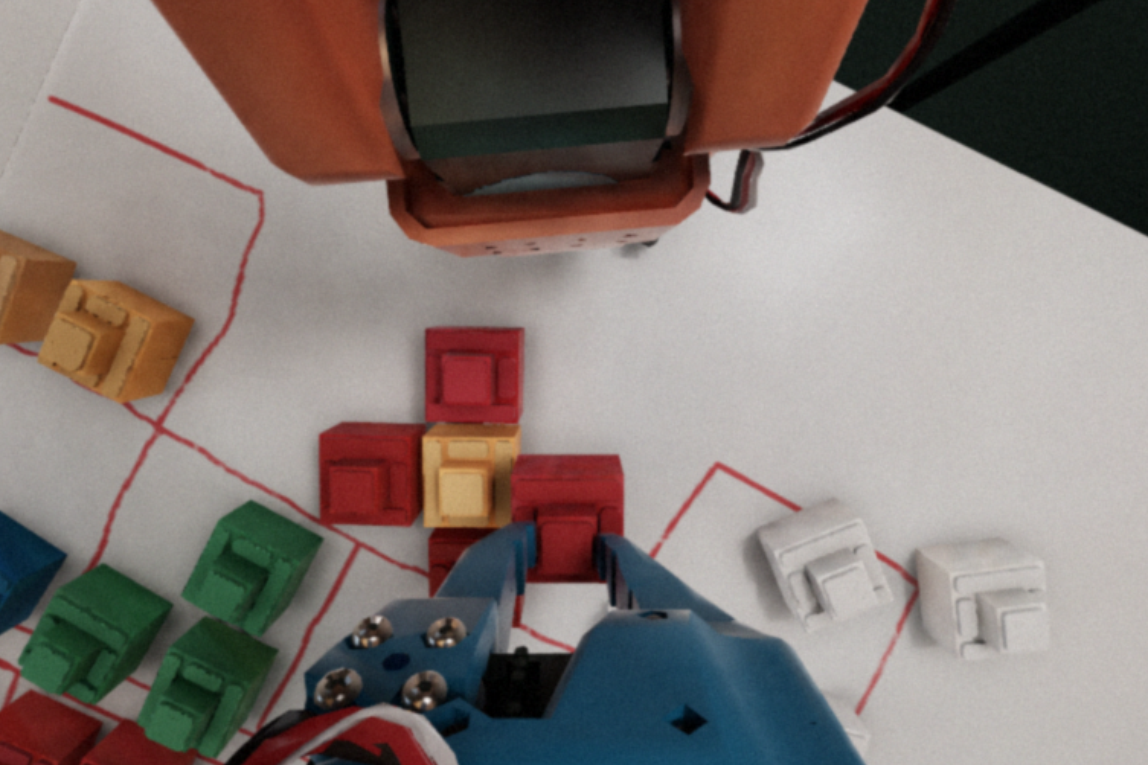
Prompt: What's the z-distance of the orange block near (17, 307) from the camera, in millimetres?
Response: 190 mm

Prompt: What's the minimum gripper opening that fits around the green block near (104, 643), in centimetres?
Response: 3.9 cm

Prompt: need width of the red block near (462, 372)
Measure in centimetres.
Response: 3.4 cm

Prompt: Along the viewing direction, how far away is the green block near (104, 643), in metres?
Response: 0.196 m

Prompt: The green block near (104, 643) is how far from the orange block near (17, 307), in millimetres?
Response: 123 mm

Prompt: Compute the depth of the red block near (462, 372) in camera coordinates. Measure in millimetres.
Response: 174 mm

